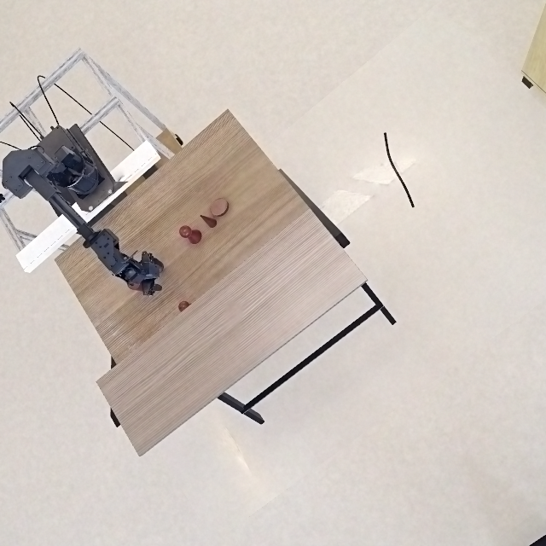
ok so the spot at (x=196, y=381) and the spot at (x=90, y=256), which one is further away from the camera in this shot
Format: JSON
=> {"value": "spot at (x=90, y=256)"}
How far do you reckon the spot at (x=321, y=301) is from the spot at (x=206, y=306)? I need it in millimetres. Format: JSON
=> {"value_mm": 259}
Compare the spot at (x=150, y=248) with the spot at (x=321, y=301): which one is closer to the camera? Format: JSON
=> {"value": "spot at (x=321, y=301)"}
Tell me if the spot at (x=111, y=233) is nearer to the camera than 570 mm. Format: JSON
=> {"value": false}
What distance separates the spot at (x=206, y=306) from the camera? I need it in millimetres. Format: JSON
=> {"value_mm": 1164}
